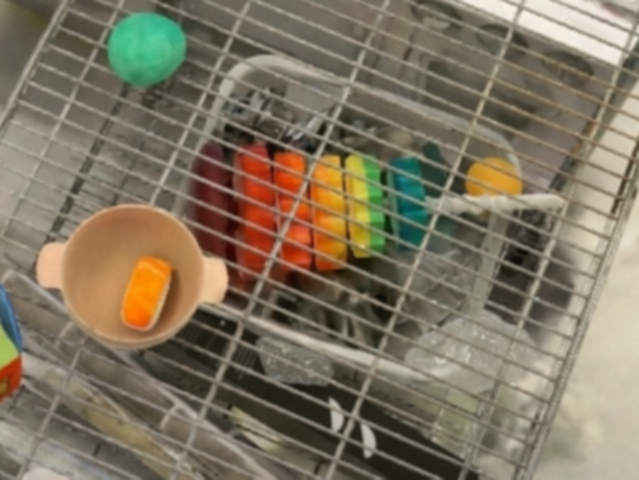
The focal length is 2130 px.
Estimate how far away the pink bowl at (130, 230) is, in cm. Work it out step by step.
Real size ≈ 12.3 cm
Opposite edges: (84, 222), (182, 328)
Size in the image = √((182 − 84)² + (328 − 222)²) = 144 px
Distance = focal length × real size / size in the image = 2130 × 12.3 / 144 = 181.9 cm
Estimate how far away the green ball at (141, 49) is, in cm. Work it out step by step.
Real size ≈ 6.7 cm
Opposite edges: (108, 49), (185, 49)
Size in the image = 185 − 108 = 77 px
Distance = focal length × real size / size in the image = 2130 × 6.7 / 77 = 185.3 cm
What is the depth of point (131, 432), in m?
2.296
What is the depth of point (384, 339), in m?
1.816
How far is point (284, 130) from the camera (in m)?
2.385
